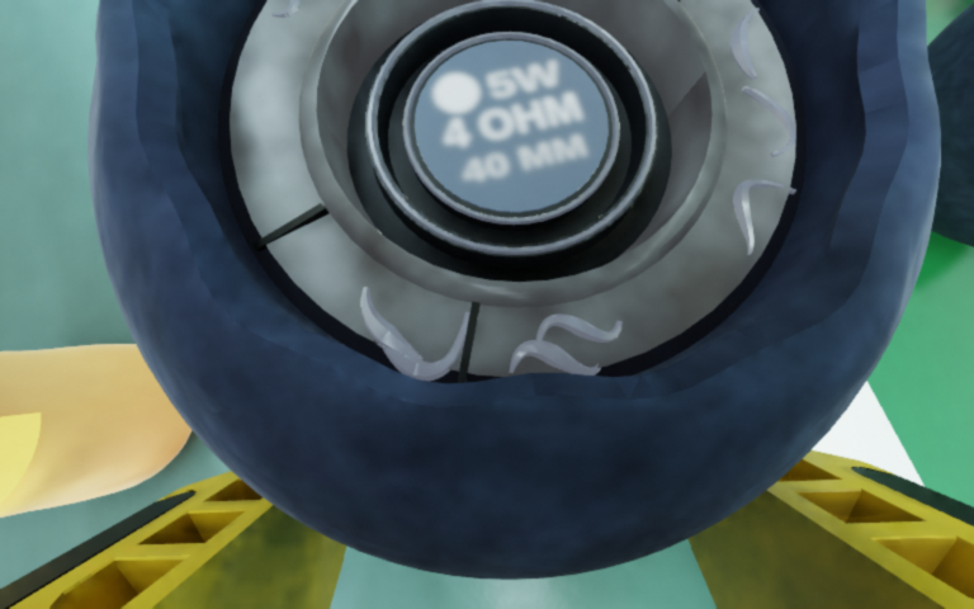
Q: L/R offset to the spot at (969,144) from the tips? Use meters.
A: Right 0.183 m.
Q: L/R offset to the spot at (109,412) from the tips? Use meters.
A: Left 0.121 m.
Q: L/R offset to the spot at (968,80) from the tips? Use meters.
A: Right 0.180 m.
Q: Teleop check — nudging the hand 0.04 m forward, would it still be short of the spot at (968,80)?
A: Yes.
Q: In the picture from the camera on the wrist, what's the up/down difference between the spot at (968,80) and the gripper's direction line? Use meters.
A: Up 0.106 m.
